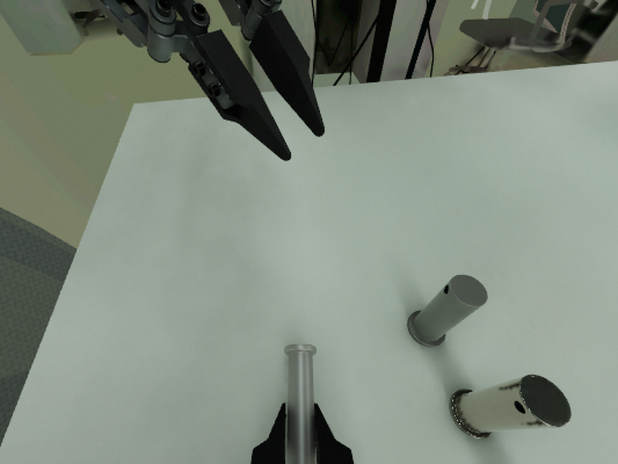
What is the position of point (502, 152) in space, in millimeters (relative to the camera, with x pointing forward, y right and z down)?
(347, 240, -99)

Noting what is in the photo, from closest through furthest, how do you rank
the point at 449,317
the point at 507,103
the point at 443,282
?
the point at 449,317 < the point at 443,282 < the point at 507,103

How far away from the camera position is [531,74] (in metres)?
0.497

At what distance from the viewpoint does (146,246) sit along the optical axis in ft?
0.786

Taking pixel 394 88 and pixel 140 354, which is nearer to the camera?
pixel 140 354

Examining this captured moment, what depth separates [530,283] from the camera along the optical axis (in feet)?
0.758

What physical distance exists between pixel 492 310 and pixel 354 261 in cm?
11.0

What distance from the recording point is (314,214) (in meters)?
0.272

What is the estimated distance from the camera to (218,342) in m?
0.190

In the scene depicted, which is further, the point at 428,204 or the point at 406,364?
the point at 428,204

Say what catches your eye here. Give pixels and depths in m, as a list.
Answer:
- thin pin (304, 374): 0.138 m
- silver metal pin (488, 405): 0.141 m

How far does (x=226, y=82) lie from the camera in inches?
4.30

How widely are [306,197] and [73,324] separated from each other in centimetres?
22.6

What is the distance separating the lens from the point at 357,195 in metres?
0.291

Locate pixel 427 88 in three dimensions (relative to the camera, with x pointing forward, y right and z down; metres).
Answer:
(0.455, 0.195, -0.239)

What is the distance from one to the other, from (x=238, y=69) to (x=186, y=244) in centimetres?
17.5

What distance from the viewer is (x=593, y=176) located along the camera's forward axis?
1.053 ft

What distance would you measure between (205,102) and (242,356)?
387 mm
